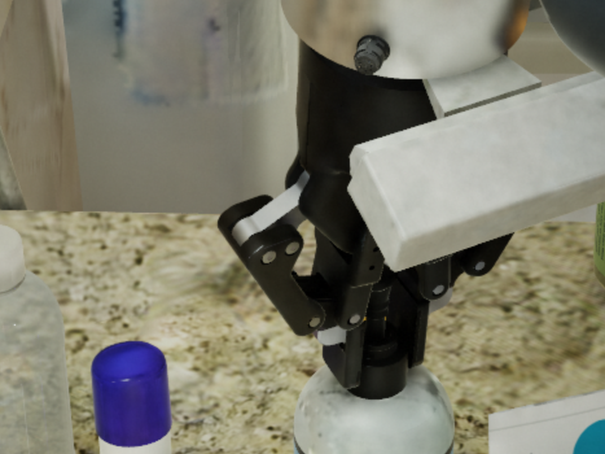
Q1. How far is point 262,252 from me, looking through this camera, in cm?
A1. In this image, the depth of point 262,252 is roughly 82.7 centimetres.

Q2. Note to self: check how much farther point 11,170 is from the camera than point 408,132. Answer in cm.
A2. Compared with point 408,132, point 11,170 is farther from the lens by 59.6 centimetres.

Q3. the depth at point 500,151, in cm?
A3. In this image, the depth of point 500,151 is roughly 74.2 centimetres.

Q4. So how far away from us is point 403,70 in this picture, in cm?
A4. Relative to the camera, point 403,70 sits at a depth of 76.5 centimetres.

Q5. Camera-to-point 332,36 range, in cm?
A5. From the viewpoint of this photo, point 332,36 is 76.6 centimetres away.

